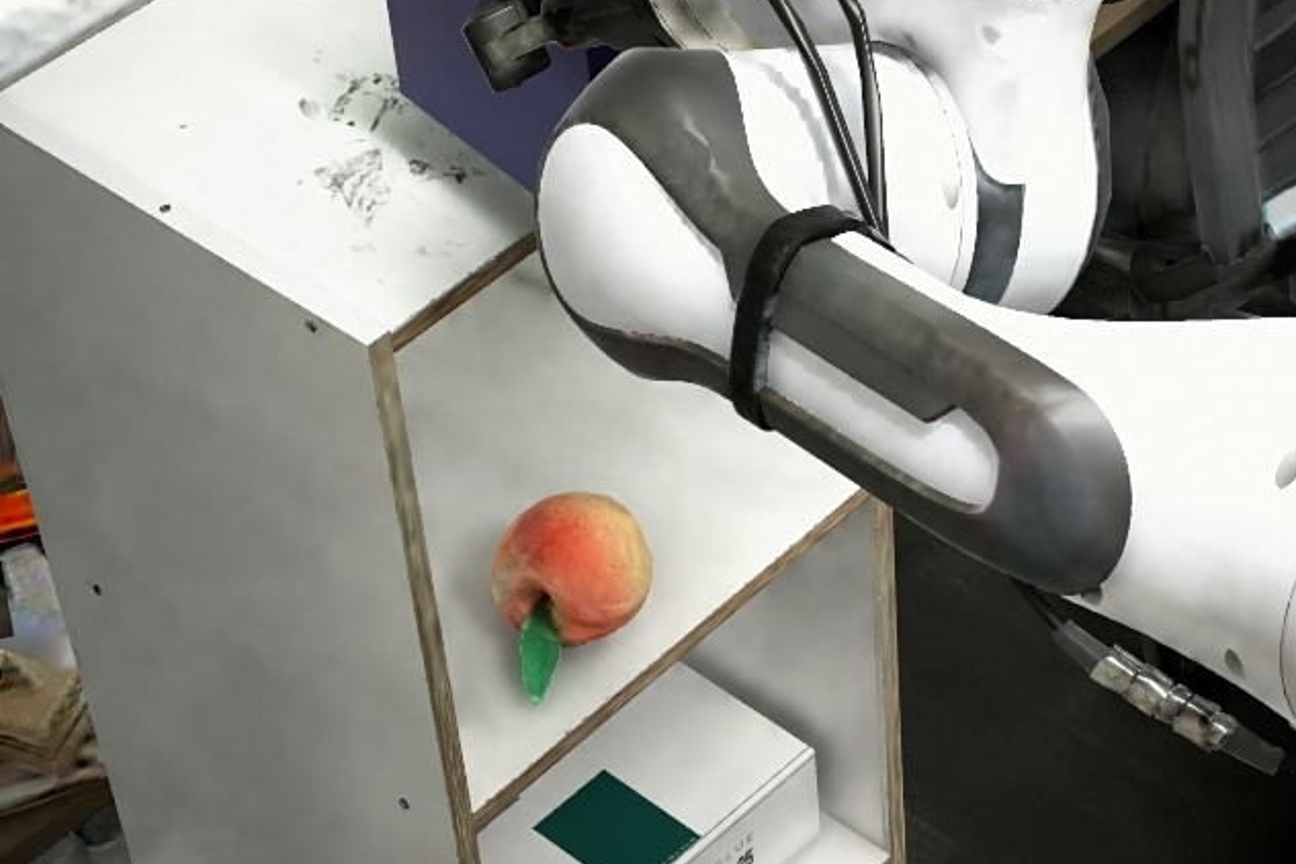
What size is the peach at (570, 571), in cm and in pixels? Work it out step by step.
True span ≈ 7.7 cm
Opposite edges: (512, 624), (632, 516)
Apparent span = √((632 − 512)² + (624 − 516)²) = 161 px
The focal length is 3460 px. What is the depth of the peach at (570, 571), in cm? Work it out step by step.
Distance from the camera = focal length × true span / apparent span = 3460 × 7.7 / 161 = 165.5 cm
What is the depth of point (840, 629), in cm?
184.9
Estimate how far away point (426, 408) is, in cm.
179.7
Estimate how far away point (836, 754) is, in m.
1.927
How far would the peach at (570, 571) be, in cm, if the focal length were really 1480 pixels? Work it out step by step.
Distance from the camera = focal length × true span / apparent span = 1480 × 7.7 / 161 = 70.8 cm
